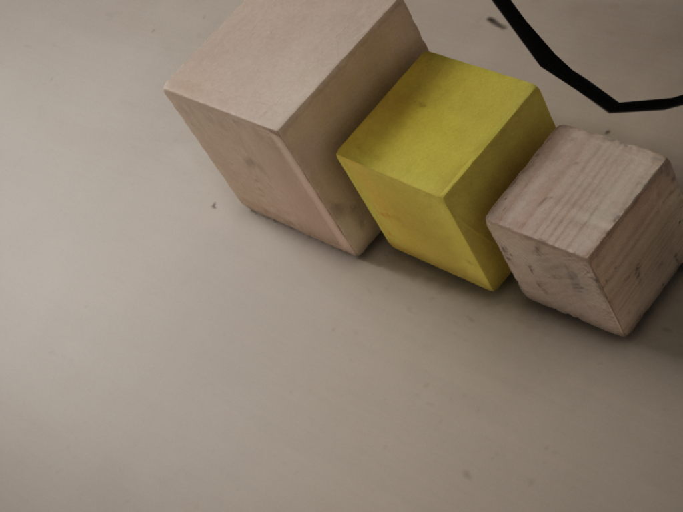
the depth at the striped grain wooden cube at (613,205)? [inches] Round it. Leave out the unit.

19

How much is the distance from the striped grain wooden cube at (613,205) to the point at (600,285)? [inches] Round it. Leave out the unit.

1

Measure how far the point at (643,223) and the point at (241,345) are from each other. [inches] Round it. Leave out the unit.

7

